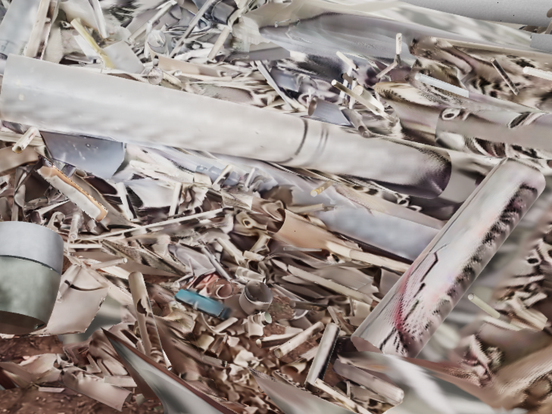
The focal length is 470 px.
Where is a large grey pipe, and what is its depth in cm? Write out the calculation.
Location: (163, 119)
Edge pixels: (1, 85), (448, 182)
Span in the image = √((448 − 1)² + (182 − 85)²) = 457 px
Physical span ≈ 133.3 cm
Distance = focal length × physical span ÷ span in the image = 470 × 133.3 ÷ 457 = 137.1 cm
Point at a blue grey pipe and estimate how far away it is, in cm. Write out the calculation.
Location: (376, 222)
Edge pixels: (364, 245), (374, 210)
Span in the image = √((374 − 364)² + (245 − 210)²) = 36 px
Physical span ≈ 12.0 cm
Distance = focal length × physical span ÷ span in the image = 470 × 12.0 ÷ 36 = 156.7 cm
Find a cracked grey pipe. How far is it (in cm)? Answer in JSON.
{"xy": [413, 311], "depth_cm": 114.1}
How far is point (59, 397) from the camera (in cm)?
100.5
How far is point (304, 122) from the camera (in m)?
1.419
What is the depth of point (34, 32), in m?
1.480
